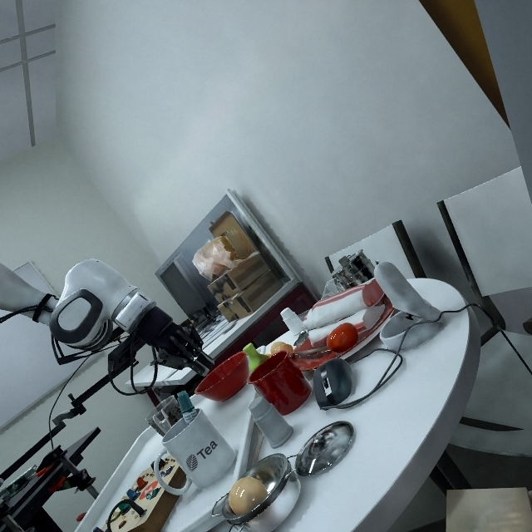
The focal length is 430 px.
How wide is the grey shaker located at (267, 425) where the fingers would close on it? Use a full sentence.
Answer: From the image, the width of the grey shaker located at (267, 425) is estimated at 38 mm.
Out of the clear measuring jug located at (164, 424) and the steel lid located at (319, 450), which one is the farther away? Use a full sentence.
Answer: In terms of distance to the camera, between the clear measuring jug located at (164, 424) and the steel lid located at (319, 450) the larger belongs to the clear measuring jug.
